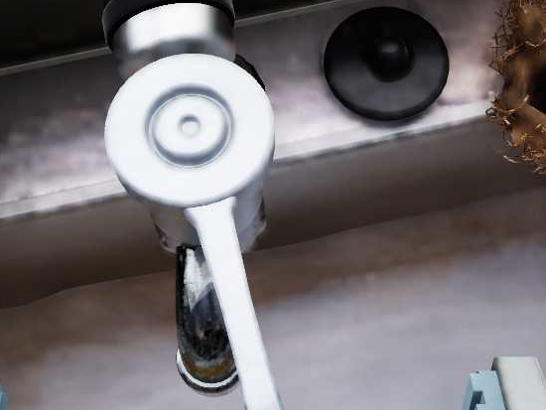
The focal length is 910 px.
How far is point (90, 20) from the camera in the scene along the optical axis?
335 millimetres

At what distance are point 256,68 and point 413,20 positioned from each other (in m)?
0.062

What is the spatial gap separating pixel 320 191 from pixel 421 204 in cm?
7.2

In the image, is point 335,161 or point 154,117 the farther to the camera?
point 335,161

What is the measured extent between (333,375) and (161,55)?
255 mm

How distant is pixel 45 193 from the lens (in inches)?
13.15

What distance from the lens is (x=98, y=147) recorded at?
340 mm

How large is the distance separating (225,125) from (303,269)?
289mm

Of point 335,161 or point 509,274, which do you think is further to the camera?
point 509,274

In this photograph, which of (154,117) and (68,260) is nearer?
(154,117)

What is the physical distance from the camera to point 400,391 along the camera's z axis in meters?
0.416

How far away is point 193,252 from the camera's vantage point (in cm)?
17.9

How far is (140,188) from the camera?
0.148 metres

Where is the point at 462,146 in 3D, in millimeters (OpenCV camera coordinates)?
(76, -23, 365)

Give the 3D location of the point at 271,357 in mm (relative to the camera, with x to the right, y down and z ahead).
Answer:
(-1, 71, 418)

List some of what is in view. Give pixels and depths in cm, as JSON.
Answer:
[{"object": "black sink stopper", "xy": [379, 53], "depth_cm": 33.0}, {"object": "white tap lever", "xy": [181, 159], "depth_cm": 15.0}]

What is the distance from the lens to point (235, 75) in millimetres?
155

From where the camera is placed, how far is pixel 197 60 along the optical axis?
0.513ft
